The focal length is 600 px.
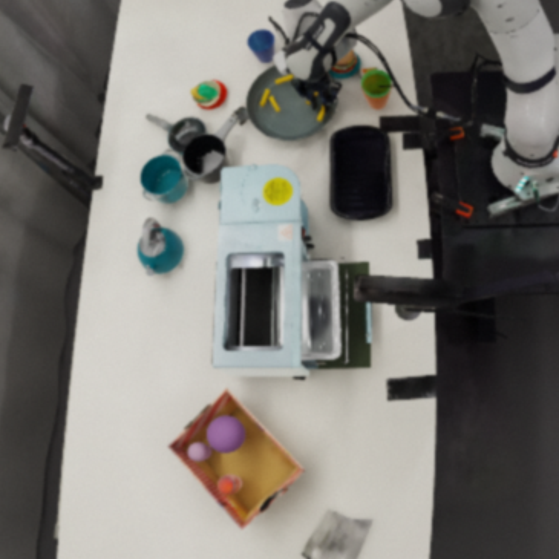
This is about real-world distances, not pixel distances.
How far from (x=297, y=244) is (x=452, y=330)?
1.038 m

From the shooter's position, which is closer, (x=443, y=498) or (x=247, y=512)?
(x=247, y=512)

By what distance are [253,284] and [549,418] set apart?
1244 millimetres

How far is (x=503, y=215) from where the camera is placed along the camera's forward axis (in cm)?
137.1

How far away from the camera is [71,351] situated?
229.0 cm

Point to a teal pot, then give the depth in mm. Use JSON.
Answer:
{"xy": [156, 178], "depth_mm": 1578}

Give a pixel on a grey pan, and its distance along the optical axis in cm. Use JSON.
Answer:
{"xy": [294, 118], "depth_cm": 155.3}

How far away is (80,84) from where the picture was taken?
231.8 cm

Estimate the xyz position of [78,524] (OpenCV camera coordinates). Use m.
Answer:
(-0.485, 0.633, 1.364)

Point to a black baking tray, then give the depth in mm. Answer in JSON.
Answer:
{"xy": [363, 167], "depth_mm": 1487}

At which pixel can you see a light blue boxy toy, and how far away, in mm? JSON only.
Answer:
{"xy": [258, 253], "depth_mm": 1275}

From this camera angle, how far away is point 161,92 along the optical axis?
1.658 meters

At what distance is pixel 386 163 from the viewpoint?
1.449 meters

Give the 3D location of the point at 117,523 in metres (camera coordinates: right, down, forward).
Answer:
(-0.380, 0.610, 1.353)

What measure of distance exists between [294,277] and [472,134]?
620 millimetres

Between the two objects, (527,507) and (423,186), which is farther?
(527,507)

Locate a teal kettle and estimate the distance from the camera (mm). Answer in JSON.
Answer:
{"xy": [176, 253], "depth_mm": 1472}

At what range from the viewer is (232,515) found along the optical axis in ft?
4.025

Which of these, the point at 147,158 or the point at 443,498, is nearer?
the point at 147,158

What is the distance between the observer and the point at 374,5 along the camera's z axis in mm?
1015

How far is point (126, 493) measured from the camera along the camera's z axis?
1.370 meters

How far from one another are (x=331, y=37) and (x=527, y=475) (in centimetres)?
159.7

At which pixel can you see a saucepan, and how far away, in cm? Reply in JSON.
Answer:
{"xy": [212, 149], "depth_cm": 157.0}
